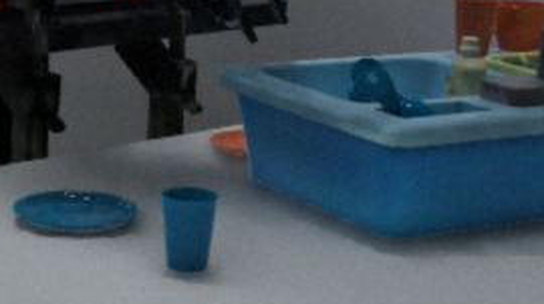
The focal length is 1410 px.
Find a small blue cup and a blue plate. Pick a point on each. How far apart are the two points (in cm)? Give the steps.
Small blue cup: pixel (186, 226), depth ≈ 98.9 cm
Blue plate: pixel (71, 214), depth ≈ 112.3 cm
Difference across the image ≈ 9.4 cm
Depth difference = 112.3 - 98.9 = 13.4 cm
Distance = √(difference across the image² + depth difference²) = √(9.4² + 13.4²) = 16.4 cm
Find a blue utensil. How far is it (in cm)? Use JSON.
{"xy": [383, 95], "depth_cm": 107.0}
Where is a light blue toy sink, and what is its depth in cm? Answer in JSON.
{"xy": [289, 89], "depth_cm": 115.9}
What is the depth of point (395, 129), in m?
1.045
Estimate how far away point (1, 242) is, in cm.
105.8
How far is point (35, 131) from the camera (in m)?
1.365
